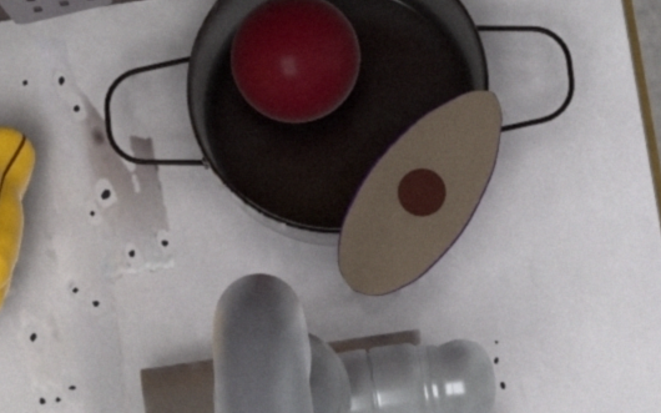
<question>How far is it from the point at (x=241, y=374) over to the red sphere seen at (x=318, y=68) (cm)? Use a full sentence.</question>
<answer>Between the point at (x=241, y=374) and the red sphere seen at (x=318, y=68), the distance is 24.8 cm.</answer>
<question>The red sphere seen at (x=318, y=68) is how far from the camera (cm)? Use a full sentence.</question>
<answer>The red sphere seen at (x=318, y=68) sits 77.7 cm from the camera.</answer>
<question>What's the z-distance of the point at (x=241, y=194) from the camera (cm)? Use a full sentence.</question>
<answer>In camera coordinates, the point at (x=241, y=194) has a depth of 77.7 cm.</answer>
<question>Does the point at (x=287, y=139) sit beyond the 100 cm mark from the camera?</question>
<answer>No.</answer>
